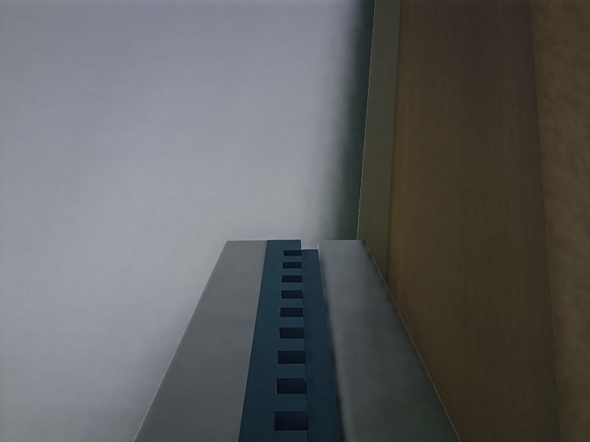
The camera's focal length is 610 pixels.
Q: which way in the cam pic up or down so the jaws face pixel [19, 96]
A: up
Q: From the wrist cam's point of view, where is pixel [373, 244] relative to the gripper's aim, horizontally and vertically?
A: 1.1 centimeters to the right and 0.7 centimeters up
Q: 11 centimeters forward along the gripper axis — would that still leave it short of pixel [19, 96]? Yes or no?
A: no
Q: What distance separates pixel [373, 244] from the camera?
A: 8.7 centimeters
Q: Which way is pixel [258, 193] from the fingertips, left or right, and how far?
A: 0.7 centimeters to the left
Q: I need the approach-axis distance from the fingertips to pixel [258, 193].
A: 5.0 centimeters
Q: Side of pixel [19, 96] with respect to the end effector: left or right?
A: left
